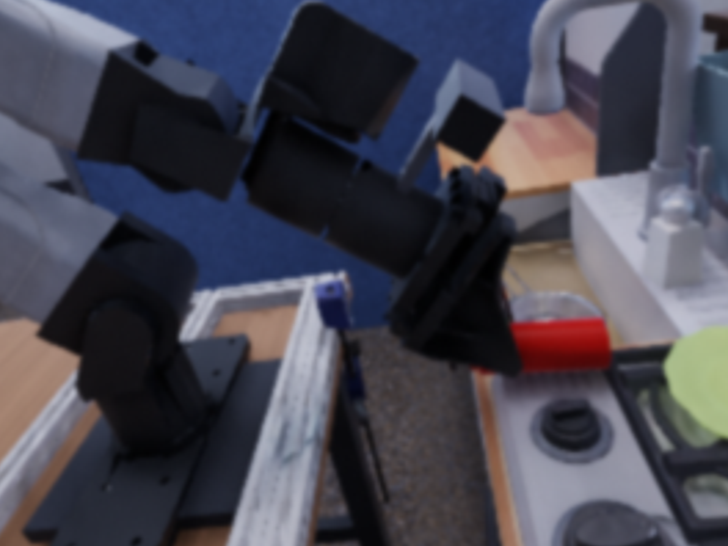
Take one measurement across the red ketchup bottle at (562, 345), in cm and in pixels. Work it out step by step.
True size ≈ 5.7 cm
Edges: (519, 348), (609, 342)
Size in pixels = √((609 − 519)² + (348 − 342)²) = 90 px
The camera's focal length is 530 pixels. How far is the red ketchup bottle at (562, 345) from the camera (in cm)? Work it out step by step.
Distance = focal length × true size ÷ size in pixels = 530 × 5.7 ÷ 90 = 33.6 cm
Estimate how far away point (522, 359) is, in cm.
34.8
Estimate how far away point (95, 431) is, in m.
0.399
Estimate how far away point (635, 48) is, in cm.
60.4
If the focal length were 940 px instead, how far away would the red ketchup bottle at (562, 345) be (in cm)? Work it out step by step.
Distance = focal length × true size ÷ size in pixels = 940 × 5.7 ÷ 90 = 59.5 cm
